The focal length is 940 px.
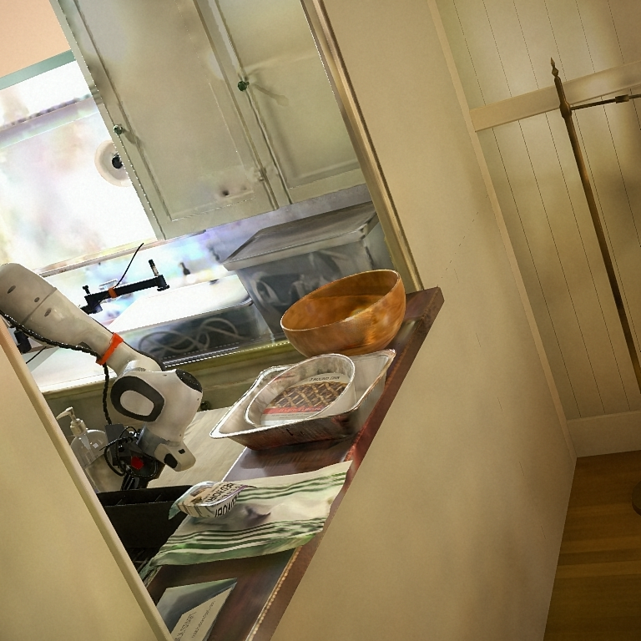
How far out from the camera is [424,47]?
2.624 meters

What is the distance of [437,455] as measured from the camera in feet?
7.034

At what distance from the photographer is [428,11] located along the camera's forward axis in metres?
2.725

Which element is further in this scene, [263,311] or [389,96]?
[263,311]

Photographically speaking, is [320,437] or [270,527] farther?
[320,437]

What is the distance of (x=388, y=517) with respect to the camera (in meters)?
1.849

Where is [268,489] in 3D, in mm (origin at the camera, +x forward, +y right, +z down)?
(1601, -88, 287)

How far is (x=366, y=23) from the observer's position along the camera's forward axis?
7.390 feet

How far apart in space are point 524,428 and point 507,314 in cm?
34.8

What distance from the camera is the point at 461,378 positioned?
238.5 cm

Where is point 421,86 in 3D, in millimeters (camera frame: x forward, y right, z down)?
(2541, 273, -630)

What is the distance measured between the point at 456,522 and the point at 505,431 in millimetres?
532

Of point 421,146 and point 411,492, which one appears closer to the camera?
point 411,492

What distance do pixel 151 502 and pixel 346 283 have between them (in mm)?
651

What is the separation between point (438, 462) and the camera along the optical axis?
2.140 m

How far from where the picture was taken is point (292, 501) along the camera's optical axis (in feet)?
5.024

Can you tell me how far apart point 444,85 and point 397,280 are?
1009 mm
